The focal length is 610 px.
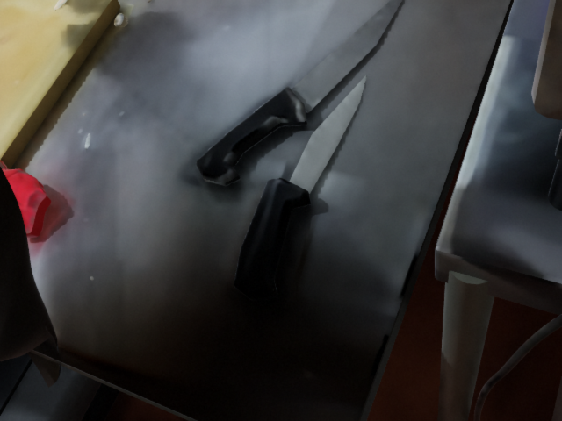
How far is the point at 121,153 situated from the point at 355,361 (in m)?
0.389

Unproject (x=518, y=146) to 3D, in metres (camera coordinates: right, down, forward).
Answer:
(0.175, -0.047, 0.452)

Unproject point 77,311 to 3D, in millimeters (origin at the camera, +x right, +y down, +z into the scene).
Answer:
(-217, 108, 654)

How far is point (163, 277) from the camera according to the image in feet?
2.144

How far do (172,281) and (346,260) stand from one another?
7.27 inches

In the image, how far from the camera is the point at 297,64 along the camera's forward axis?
77.1 centimetres

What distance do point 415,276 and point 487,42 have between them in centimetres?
30.5

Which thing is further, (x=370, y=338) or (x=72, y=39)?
(x=72, y=39)

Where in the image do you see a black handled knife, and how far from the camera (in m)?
(312, 89), 0.735 m

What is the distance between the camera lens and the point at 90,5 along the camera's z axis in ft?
2.902

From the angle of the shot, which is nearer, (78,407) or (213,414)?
(213,414)

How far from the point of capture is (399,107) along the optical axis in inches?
27.68

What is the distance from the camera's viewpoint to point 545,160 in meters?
0.441

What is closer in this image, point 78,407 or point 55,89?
point 55,89

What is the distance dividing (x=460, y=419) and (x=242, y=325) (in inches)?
12.67

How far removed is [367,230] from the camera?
631 mm

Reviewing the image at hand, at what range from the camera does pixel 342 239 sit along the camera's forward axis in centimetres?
63.2

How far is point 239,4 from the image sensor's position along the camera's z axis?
2.798 ft
